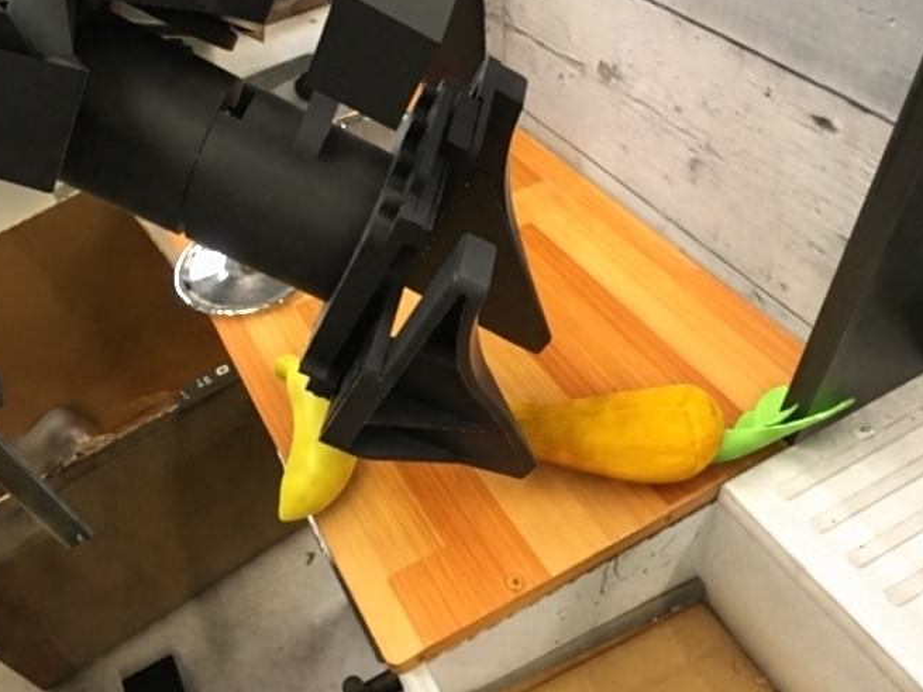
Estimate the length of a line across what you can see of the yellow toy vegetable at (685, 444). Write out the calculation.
Real size ≈ 3.9 cm
Edge pixels: (679, 385), (689, 477)
Size in the image = sqrt((689 - 679)^2 + (477 - 385)^2) = 93 px
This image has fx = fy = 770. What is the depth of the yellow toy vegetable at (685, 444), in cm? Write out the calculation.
Distance from the camera = focal length * real size / size in the image = 770 * 3.9 / 93 = 32.3 cm
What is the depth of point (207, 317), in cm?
117.6
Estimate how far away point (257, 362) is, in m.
0.428
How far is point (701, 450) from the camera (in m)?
0.310
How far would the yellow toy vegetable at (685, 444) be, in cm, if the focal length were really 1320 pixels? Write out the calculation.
Distance from the camera = focal length * real size / size in the image = 1320 * 3.9 / 93 = 55.4 cm
